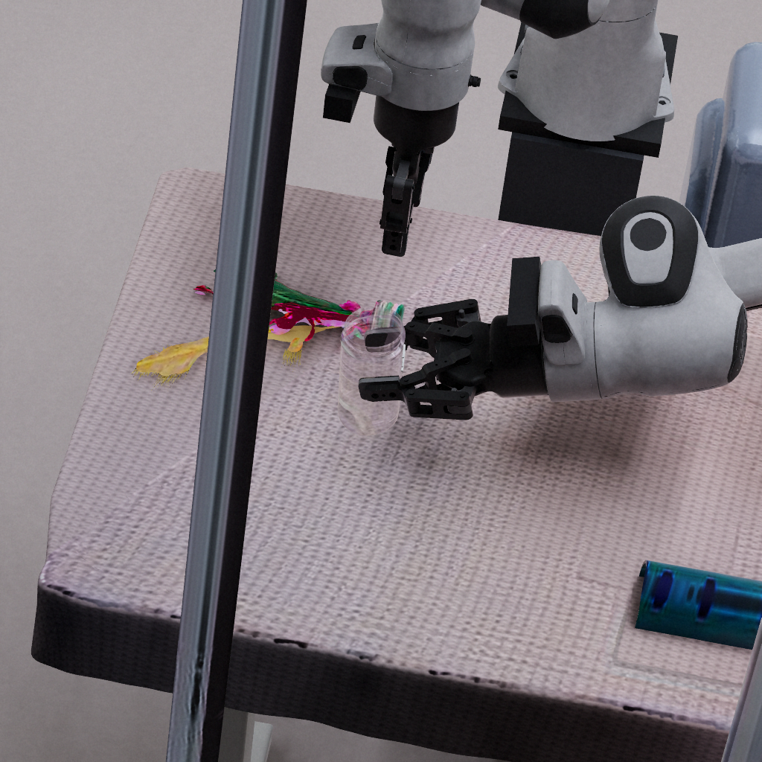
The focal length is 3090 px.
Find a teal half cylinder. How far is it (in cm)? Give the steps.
Pixel: (701, 597)
Edge pixels: (692, 638), (705, 570)
Size in pixels = √((705 - 692)² + (638 - 570)²) = 69 px
Physical size ≈ 6.1 cm
Distance from the camera = focal length × physical size / size in pixels = 3090 × 6.1 / 69 = 273.2 cm
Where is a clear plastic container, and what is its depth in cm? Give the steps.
Pixel: (353, 356)
Edge pixels: (368, 435), (374, 306)
Size in pixels = √((374 - 368)² + (435 - 306)²) = 129 px
Physical size ≈ 12.2 cm
Distance from the camera = focal length × physical size / size in pixels = 3090 × 12.2 / 129 = 292.2 cm
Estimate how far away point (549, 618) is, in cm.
270.2
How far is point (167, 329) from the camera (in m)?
2.940
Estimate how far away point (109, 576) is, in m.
2.687
